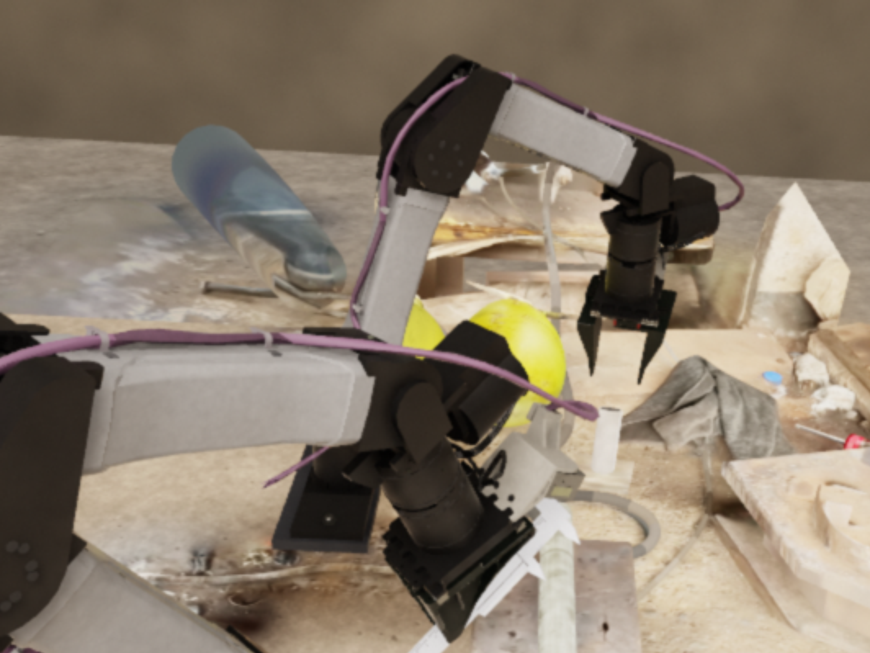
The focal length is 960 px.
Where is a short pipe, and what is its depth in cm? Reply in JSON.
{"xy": [609, 472], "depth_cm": 121.4}
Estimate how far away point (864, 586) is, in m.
0.94
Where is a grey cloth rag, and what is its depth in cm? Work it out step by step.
Position in the image: (725, 418)
Opposite edges: (646, 400), (778, 416)
Size in pixels = sqrt((778 - 646)^2 + (416 - 400)^2) = 133 px
Actual size ≈ 18.5 cm
Depth = focal length * actual size / size in pixels = 960 * 18.5 / 133 = 133.5 cm
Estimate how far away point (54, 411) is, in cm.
40.4
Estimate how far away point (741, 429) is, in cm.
128.5
